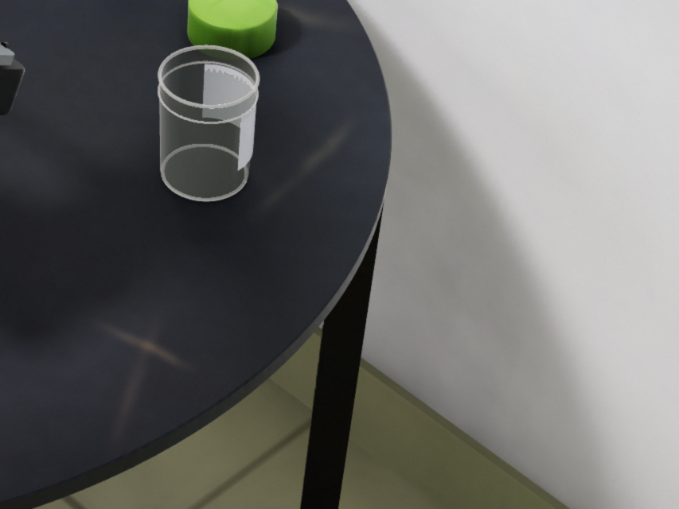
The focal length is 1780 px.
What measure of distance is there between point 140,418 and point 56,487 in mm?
52

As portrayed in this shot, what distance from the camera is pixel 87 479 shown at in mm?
760

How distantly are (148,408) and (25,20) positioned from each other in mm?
299

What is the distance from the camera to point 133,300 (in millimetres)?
836

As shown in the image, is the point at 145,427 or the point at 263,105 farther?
the point at 263,105

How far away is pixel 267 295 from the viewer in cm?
84.6

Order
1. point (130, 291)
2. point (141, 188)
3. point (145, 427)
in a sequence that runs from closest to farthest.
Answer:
1. point (145, 427)
2. point (130, 291)
3. point (141, 188)

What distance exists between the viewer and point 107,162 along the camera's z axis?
2.976ft

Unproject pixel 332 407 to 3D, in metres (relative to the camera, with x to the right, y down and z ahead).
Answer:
(-0.004, 0.092, 1.069)

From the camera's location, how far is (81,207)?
0.880 meters

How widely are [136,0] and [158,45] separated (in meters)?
0.045

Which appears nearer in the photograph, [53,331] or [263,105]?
[53,331]

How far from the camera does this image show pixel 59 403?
784 mm

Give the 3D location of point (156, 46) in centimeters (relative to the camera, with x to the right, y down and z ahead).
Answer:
(-10.1, -11.5, 98.3)

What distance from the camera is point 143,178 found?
0.900m

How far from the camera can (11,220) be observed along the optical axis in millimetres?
869

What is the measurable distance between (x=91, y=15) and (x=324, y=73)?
0.452 feet
